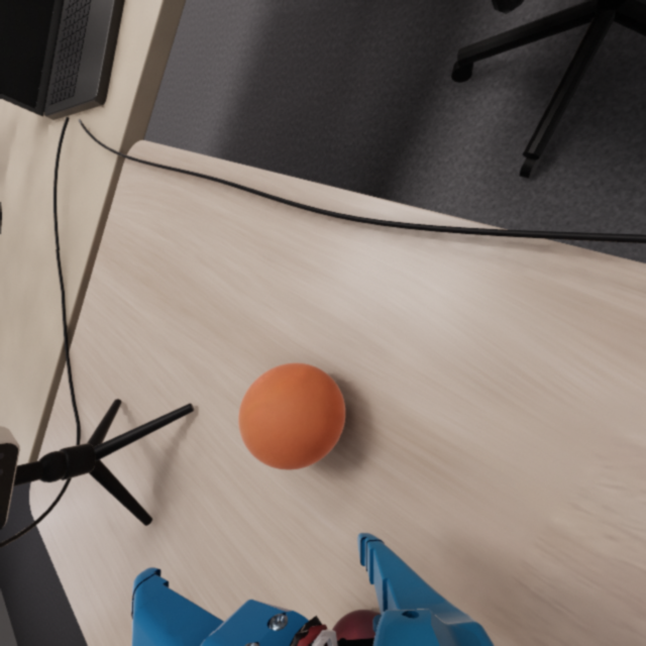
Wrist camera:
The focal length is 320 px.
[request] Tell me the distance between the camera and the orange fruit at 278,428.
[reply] The orange fruit at 278,428 sits about 18.6 centimetres away.
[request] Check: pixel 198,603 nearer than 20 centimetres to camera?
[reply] Nope
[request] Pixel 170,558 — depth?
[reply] Pixel 170,558 sits about 33.4 centimetres away.
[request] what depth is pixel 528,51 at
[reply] The camera is 85.3 centimetres from pixel 528,51.
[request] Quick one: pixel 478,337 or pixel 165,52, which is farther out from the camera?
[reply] I think pixel 165,52.
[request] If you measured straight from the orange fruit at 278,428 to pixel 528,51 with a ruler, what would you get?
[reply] I'd say 118.5 centimetres.
